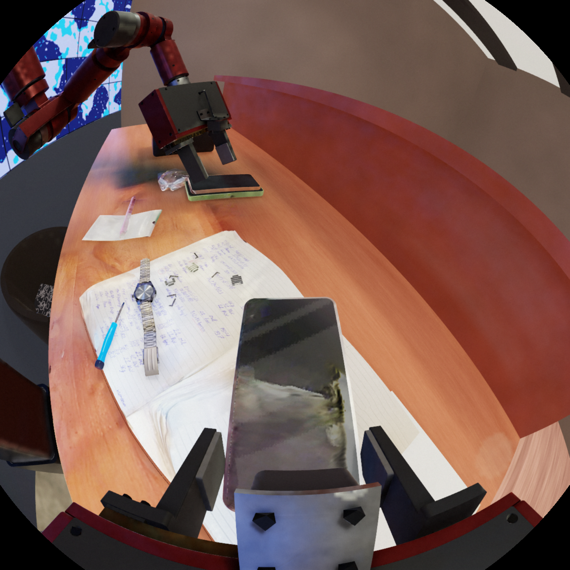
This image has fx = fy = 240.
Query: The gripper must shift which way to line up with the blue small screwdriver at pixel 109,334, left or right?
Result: left
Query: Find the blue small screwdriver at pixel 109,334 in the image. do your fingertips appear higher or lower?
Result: lower
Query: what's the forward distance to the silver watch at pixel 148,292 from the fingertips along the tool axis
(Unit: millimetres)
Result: 149 millimetres
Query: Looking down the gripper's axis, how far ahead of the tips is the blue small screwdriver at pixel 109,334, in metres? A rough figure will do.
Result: 0.10 metres
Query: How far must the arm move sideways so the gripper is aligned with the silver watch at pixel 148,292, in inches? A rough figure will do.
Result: 7 inches to the left
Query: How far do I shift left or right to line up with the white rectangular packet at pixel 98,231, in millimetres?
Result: 321 millimetres to the left
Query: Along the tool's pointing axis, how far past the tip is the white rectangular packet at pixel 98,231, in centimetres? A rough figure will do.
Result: 21 centimetres
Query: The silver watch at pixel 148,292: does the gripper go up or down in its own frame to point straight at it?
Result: up
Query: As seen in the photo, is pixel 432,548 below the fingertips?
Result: yes
